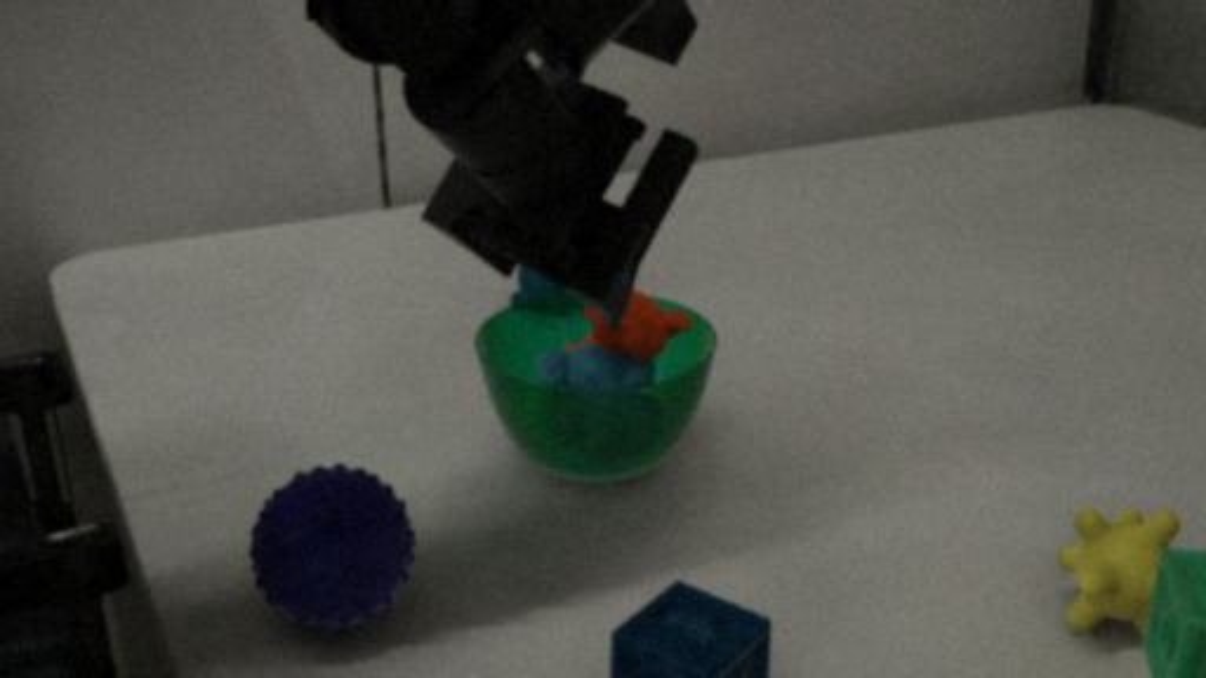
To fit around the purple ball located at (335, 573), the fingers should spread 8 centimeters.
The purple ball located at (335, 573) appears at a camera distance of 69 centimeters.
